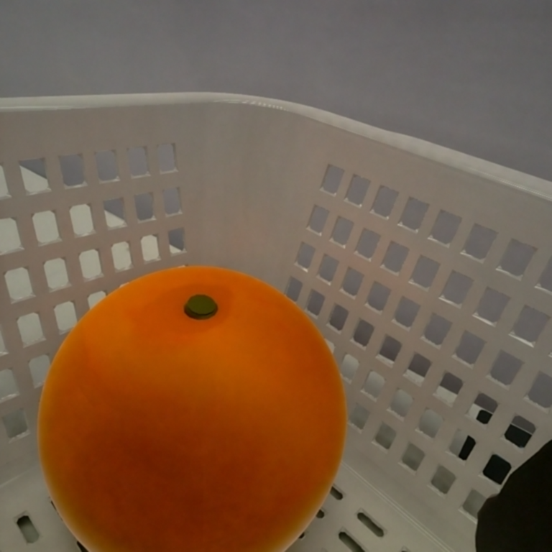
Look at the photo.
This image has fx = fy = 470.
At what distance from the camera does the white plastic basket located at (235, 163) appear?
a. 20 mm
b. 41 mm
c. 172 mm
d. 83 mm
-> c
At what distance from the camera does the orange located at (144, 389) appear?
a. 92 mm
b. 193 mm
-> a
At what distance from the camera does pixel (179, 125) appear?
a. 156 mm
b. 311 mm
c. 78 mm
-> a
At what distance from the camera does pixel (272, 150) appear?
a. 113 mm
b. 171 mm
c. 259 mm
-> b
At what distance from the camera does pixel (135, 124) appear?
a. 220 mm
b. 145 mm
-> b
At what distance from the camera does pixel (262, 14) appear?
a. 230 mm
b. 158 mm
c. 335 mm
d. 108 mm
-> a
